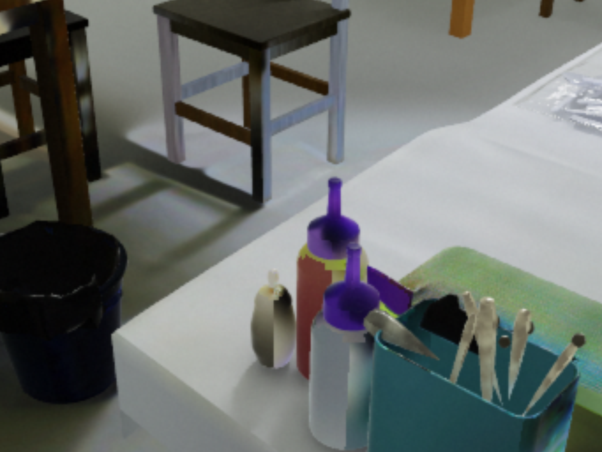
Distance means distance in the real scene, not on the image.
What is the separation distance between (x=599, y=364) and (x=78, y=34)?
196.9 centimetres

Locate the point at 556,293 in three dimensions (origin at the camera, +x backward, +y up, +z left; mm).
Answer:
(-858, -59, -221)

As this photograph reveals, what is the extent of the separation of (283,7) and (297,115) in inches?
10.77

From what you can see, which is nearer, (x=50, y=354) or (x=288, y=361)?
(x=288, y=361)

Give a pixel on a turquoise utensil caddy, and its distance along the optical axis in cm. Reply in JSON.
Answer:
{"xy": [479, 440], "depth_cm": 68.2}

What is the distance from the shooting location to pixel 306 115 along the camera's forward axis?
2628mm

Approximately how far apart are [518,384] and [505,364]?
0.68 inches

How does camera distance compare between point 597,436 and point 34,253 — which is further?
point 34,253

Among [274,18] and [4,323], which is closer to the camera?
[4,323]

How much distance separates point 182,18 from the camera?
2.521 meters

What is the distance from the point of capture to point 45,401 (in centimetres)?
193.1

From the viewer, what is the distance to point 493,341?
2.225 ft

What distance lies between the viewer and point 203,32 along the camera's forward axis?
251.3cm

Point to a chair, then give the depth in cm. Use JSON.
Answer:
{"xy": [209, 16], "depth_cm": 251.7}

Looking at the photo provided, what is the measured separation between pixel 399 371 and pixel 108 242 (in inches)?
52.39

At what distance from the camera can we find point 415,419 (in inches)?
28.27

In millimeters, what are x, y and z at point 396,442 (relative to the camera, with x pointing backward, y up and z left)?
(-742, -162, -71)

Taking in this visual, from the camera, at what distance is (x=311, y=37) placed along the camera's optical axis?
8.311 feet

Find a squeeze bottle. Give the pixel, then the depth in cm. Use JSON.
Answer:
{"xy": [341, 384], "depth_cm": 76.1}

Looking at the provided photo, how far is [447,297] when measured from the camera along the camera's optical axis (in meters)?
0.724
